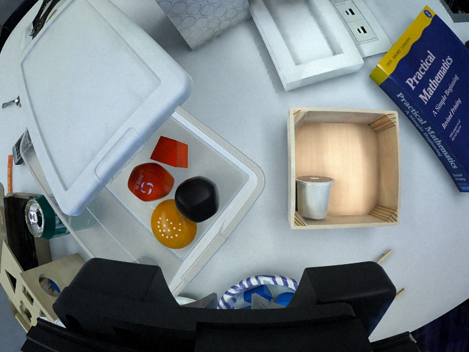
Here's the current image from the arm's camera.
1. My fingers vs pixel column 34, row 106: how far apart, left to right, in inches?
left: 11.1 inches
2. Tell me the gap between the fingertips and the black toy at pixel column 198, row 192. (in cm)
14.7 centimetres
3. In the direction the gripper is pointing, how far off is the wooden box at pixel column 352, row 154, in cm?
17.4 centimetres
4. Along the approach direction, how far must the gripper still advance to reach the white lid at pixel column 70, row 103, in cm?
13.2 centimetres
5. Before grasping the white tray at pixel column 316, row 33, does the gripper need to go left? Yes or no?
no
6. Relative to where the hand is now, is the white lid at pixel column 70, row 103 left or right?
left
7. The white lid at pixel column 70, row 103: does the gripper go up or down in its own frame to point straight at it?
up
